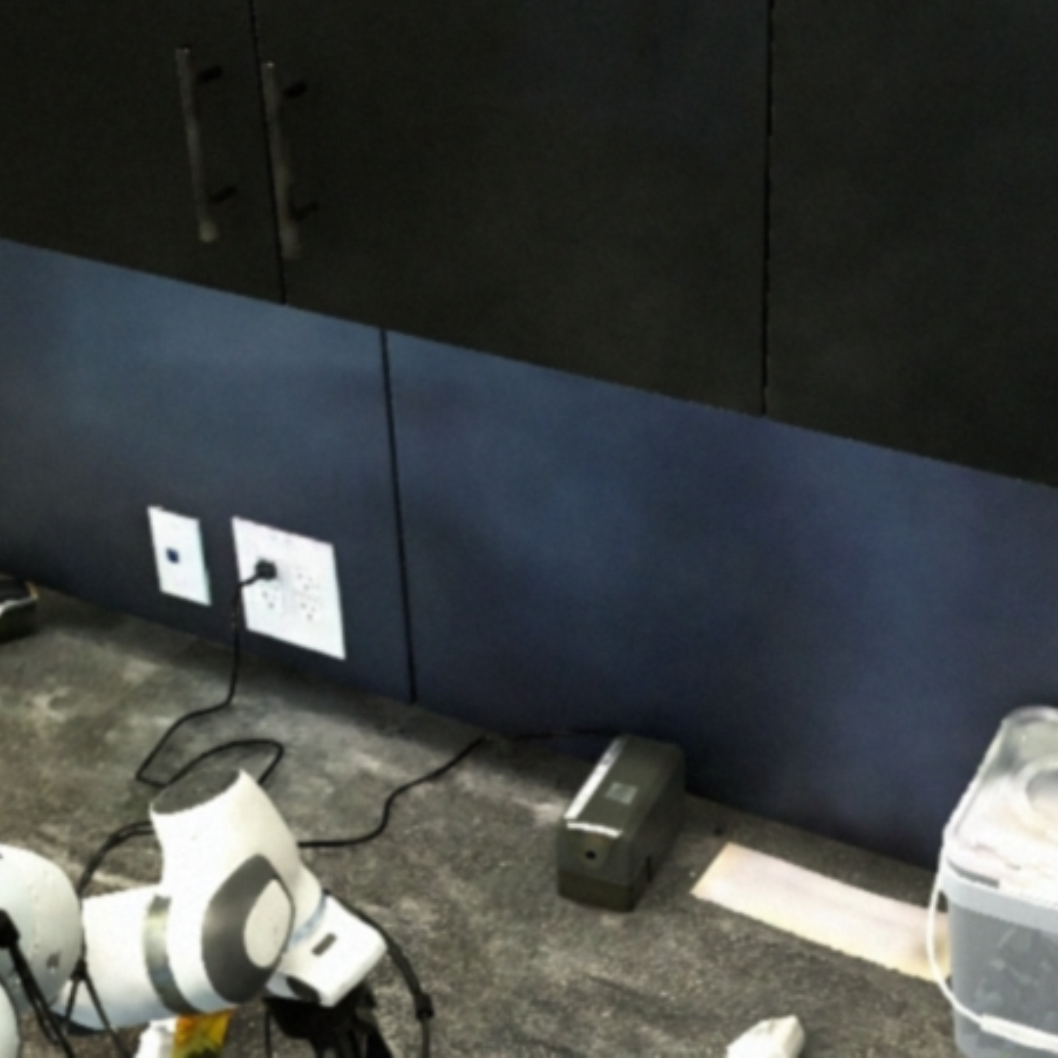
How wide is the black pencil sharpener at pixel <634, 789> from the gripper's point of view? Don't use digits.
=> Eighteen centimetres
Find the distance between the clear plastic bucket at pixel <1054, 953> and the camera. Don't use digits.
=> One hundred seventy-one centimetres
